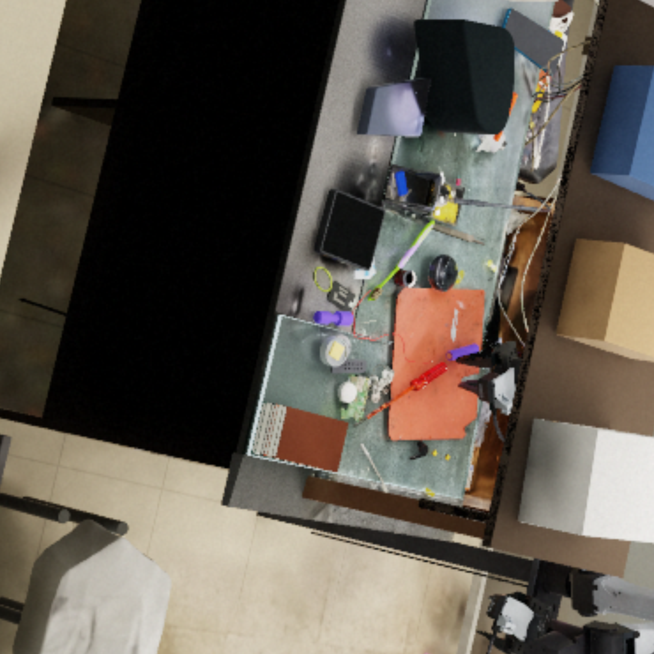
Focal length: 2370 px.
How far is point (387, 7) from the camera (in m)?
4.099
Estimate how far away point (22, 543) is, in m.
4.661
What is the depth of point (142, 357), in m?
4.226
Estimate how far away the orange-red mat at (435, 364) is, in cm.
424.0
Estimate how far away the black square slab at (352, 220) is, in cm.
412.0
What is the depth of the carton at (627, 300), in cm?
364.3
